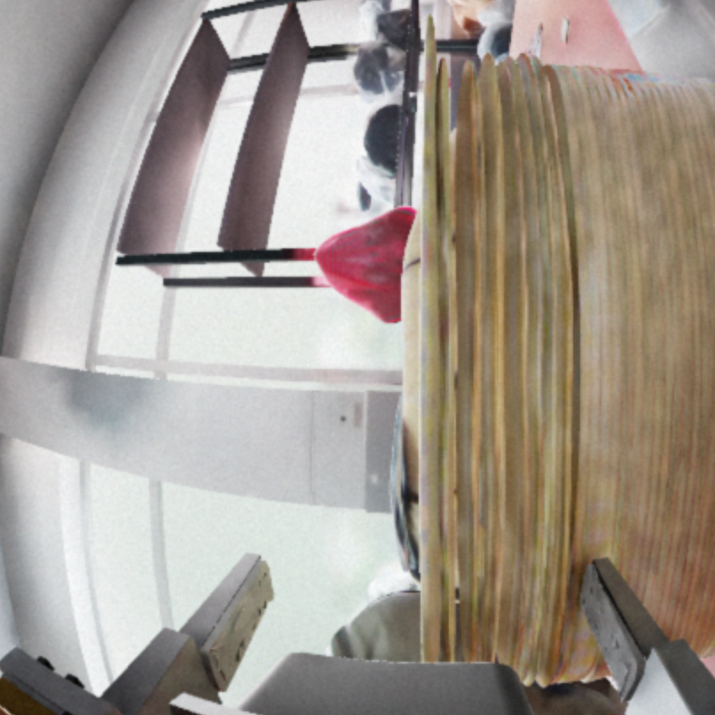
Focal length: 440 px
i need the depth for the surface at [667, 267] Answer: Looks like 111 mm.
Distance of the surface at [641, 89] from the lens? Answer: Close to 110 mm.
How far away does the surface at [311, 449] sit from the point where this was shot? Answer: I'd estimate 1495 mm.
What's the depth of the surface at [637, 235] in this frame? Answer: The camera is 114 mm from the surface at [637, 235].
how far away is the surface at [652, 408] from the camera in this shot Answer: About 114 mm from the camera.
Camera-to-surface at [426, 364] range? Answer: That's 104 mm.
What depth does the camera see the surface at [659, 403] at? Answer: I'd estimate 114 mm.
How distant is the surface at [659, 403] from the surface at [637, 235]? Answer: approx 56 mm
